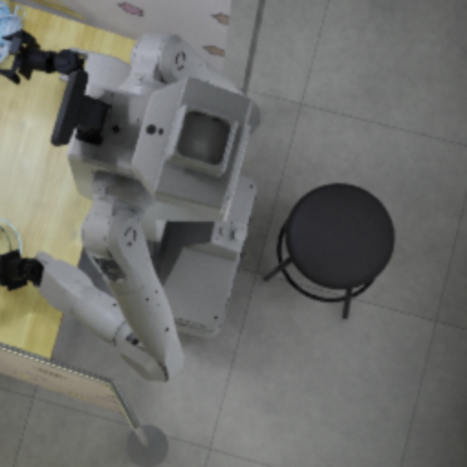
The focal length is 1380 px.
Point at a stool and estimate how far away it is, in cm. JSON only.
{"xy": [339, 224], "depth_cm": 413.1}
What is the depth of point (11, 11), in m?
4.07
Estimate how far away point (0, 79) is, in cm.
402.6
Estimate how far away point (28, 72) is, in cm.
370.9
